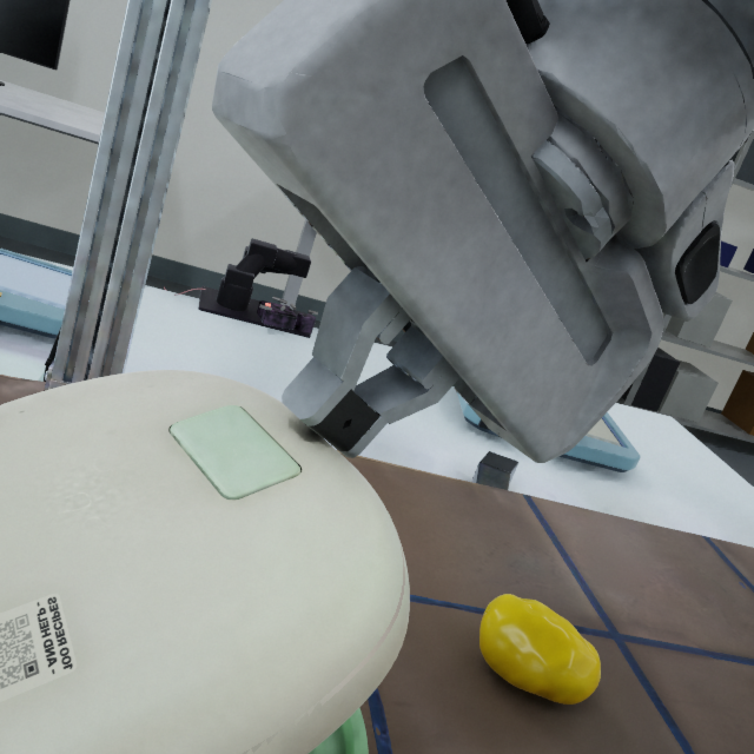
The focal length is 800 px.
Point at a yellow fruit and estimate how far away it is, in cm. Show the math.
Position in the image: (537, 647)
Endpoints: (483, 614), (594, 689)
Size in the image = √((594 − 483)² + (689 − 614)²) = 134 px
True size ≈ 9.0 cm
Depth = focal length × true size / size in the image = 800 × 9.0 / 134 = 53.7 cm
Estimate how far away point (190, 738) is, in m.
0.174
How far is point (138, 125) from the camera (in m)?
0.683
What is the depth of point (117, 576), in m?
0.202
